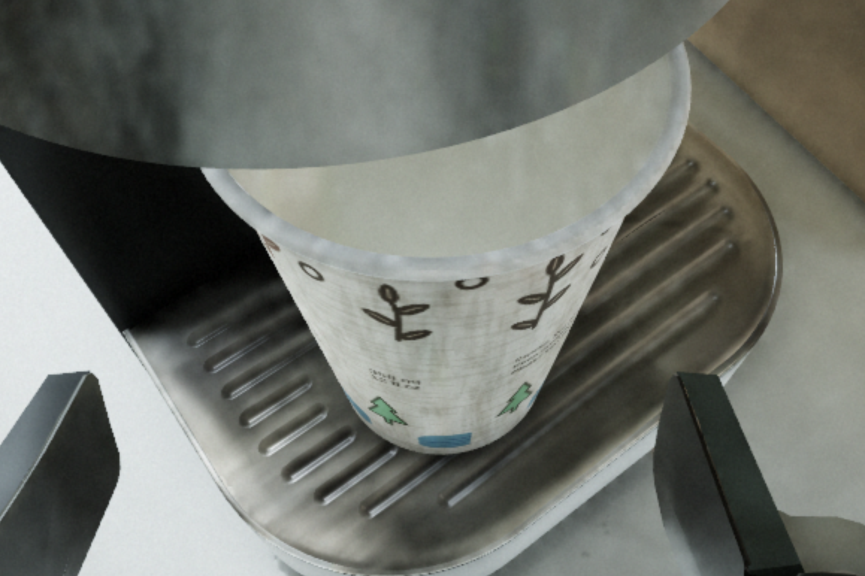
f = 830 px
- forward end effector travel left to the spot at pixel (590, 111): 64mm
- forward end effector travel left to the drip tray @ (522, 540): 48mm
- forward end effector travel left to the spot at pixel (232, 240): 111mm
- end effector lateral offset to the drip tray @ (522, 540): 31mm to the right
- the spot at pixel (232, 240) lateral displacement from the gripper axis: 55mm to the left
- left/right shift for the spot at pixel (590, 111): 41mm to the right
